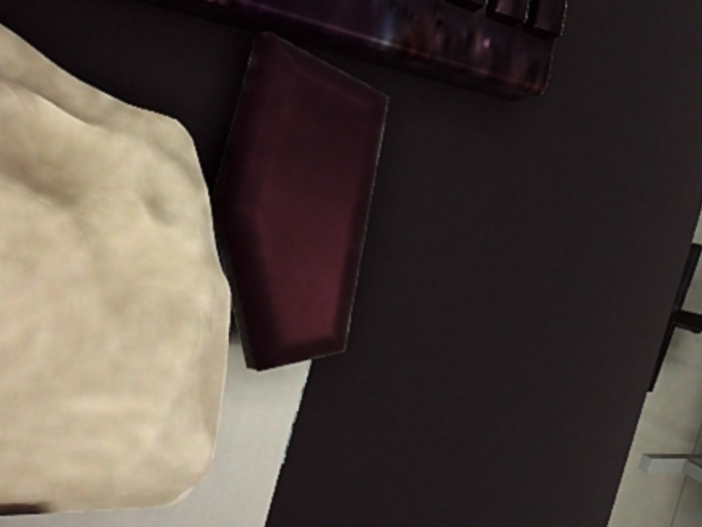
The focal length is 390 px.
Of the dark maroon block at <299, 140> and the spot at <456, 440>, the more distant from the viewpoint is the spot at <456, 440>.
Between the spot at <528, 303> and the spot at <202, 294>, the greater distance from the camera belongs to the spot at <528, 303>.
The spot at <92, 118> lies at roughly 7.1 cm from the camera.
